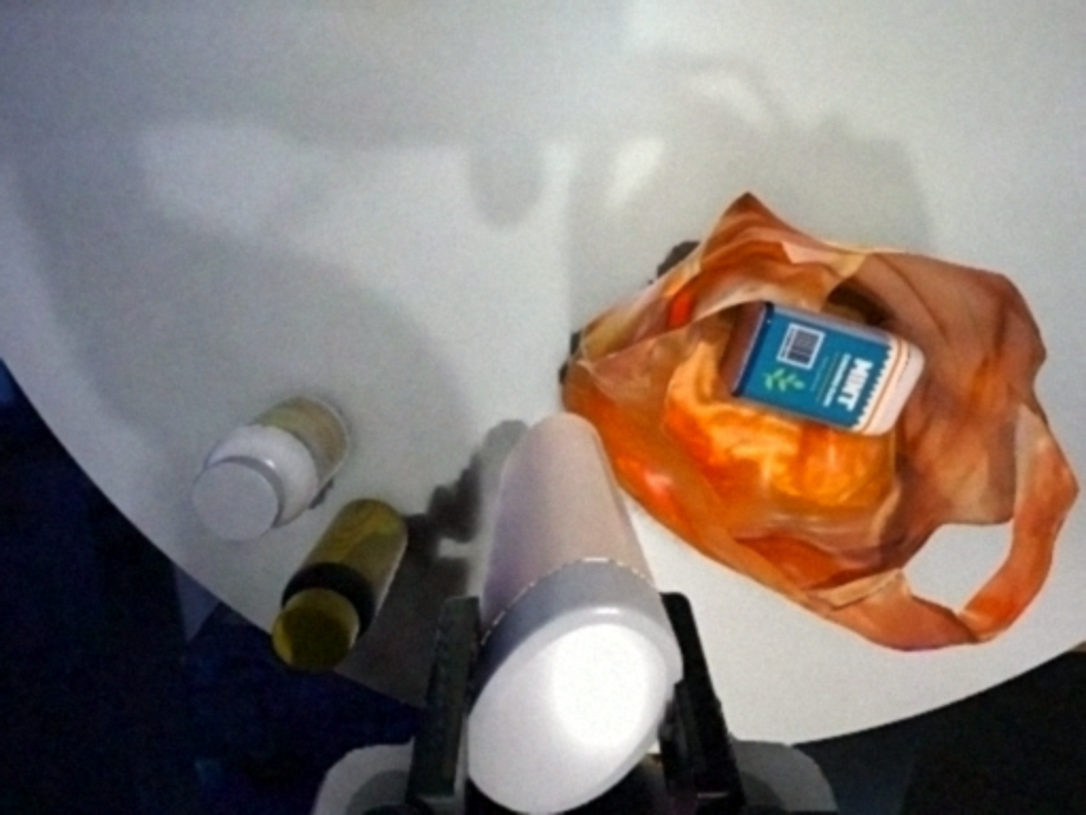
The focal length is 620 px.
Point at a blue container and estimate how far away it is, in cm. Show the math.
Pixel: (764, 363)
Edge pixels: (805, 418), (835, 316)
Apparent span = √((835 − 805)² + (418 − 316)²) = 106 px
Actual span ≈ 5.7 cm
Depth = focal length × actual span ÷ apparent span = 620 × 5.7 ÷ 106 = 33.3 cm
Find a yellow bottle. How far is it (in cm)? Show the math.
Pixel: (359, 567)
Edge pixels: (313, 545), (389, 581)
Apparent span = √((389 − 313)² + (581 − 545)²) = 84 px
Actual span ≈ 4.7 cm
Depth = focal length × actual span ÷ apparent span = 620 × 4.7 ÷ 84 = 34.7 cm
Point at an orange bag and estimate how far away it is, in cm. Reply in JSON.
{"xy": [781, 493], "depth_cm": 39.5}
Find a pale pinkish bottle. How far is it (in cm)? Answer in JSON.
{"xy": [546, 491], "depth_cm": 14.4}
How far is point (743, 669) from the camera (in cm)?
44.2
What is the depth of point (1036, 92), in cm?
33.5
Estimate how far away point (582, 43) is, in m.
0.327
